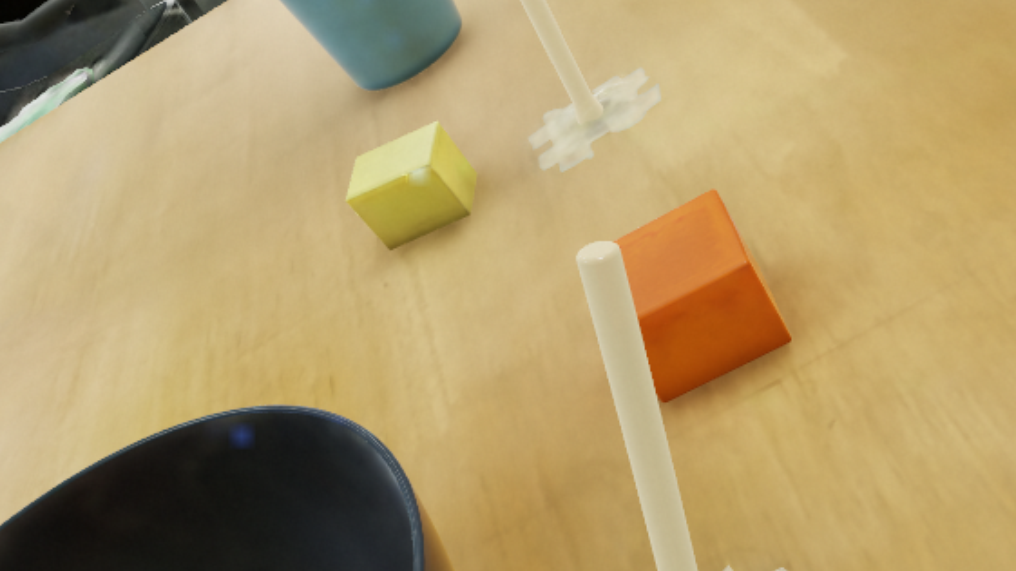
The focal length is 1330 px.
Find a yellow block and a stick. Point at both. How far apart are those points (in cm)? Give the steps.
Yellow block: at (415, 196), depth ~ 45.3 cm
Stick: at (651, 484), depth ~ 23.5 cm
Difference across the image ~ 10.5 cm
Depth difference = 45.3 - 23.5 = 21.8 cm
Total distance = sqrt(difference across the image**2 + depth difference**2) = sqrt(10.5**2 + 21.8**2) = 24.2 cm
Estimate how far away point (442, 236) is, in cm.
46.0
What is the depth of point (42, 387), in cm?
53.7
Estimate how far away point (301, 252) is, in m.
0.51
